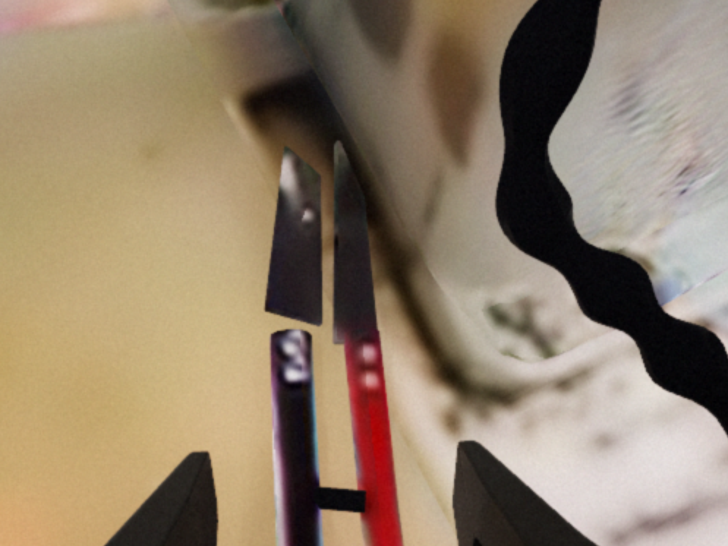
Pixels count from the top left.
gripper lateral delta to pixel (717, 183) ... Right by 0.08 metres.
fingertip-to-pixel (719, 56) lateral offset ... Right by 0.05 metres.
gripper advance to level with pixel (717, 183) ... 0.06 metres.
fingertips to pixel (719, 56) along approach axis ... 0.02 metres.
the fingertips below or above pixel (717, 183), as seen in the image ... Below.
